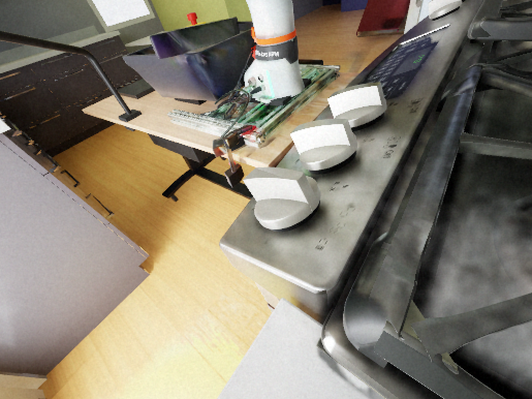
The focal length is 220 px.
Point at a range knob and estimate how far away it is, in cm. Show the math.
Position in the image: (351, 102)
Endpoints: (352, 85), (366, 127)
Span in pixels = √((366 − 352)² + (127 − 85)²) = 44 px
Real span ≈ 4.6 cm
Distance = focal length × real span ÷ span in pixels = 220 × 4.6 ÷ 44 = 23.0 cm
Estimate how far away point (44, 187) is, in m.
0.77
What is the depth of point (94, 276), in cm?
99.5
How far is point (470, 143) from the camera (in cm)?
14.2
